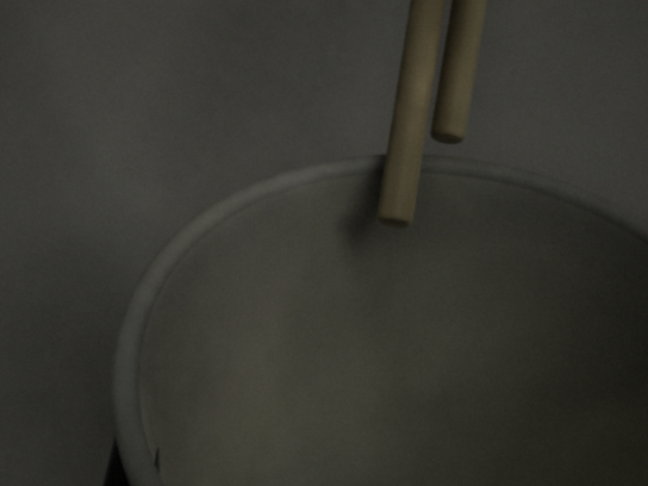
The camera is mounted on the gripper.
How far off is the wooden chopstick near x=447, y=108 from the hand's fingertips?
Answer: I'd put it at 5.8 centimeters.
